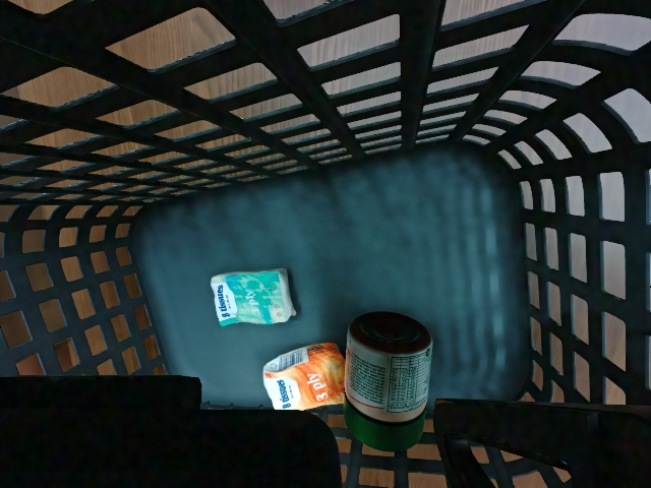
To aim directly at point column 458, row 195, the end effector must shift, in its own camera frame, up.
To aim directly at the grey plastic basket at column 404, row 205, the end effector must shift, in its own camera frame, up.
To aim directly at the green tissue pack at column 263, row 305, the end effector must shift, in its own camera frame, up.
To aim directly at point column 336, row 189, the end effector must shift, in its own camera frame, up.
To aim directly at point column 145, row 163, the end effector must shift, in its own camera frame, up.
The separation between the fingertips and the jar at column 377, row 361 measures 103 millimetres.
